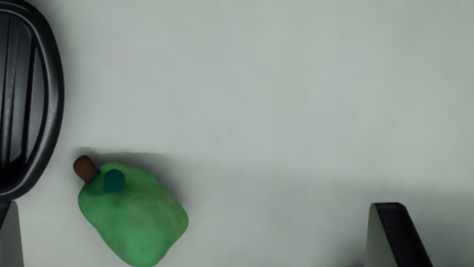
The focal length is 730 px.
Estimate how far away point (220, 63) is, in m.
0.553
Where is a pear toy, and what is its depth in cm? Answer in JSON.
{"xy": [153, 211], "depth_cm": 52.2}
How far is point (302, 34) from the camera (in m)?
0.554
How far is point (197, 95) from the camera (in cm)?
55.8
